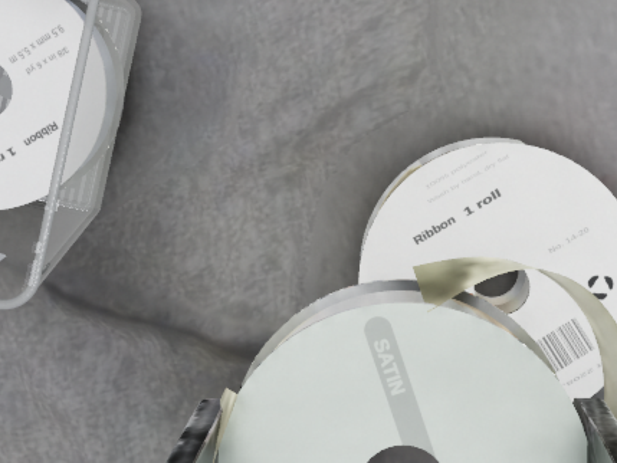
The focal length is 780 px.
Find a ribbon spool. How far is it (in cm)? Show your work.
Location: (391, 364)
Edge pixels: (428, 263), (428, 452)
Size in the image = 452 - 263 = 189 px
Actual size ~ 4.1 cm
Depth = focal length * actual size / size in the image = 780 * 4.1 / 189 = 16.9 cm
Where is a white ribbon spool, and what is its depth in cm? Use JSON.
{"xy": [0, 15], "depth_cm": 25.8}
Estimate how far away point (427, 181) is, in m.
0.266
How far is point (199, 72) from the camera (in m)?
0.284
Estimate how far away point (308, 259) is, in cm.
28.9
